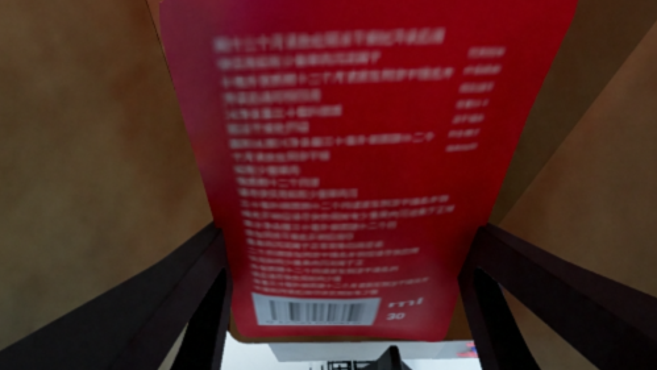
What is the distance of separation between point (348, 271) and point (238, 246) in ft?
0.092

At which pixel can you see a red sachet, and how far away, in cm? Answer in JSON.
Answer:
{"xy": [364, 162], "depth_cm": 8.0}

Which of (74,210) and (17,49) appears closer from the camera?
(17,49)

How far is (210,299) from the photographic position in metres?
0.094

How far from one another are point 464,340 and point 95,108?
0.583 feet

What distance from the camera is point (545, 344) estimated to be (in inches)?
6.38

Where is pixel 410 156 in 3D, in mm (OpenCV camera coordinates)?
(16, -6, 80)

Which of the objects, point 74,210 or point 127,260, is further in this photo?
point 127,260

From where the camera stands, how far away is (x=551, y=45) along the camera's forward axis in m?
0.070

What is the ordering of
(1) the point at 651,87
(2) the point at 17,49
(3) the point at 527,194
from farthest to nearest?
(3) the point at 527,194 > (1) the point at 651,87 > (2) the point at 17,49

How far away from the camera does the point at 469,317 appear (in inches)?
4.06

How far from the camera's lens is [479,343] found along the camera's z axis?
3.86 inches

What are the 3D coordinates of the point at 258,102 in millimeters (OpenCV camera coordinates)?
(-13, -15, 69)

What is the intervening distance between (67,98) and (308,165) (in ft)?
0.191

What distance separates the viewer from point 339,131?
2.95 inches

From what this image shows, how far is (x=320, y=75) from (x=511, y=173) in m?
0.160

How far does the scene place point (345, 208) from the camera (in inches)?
3.41

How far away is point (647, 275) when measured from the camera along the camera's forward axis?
0.384 feet
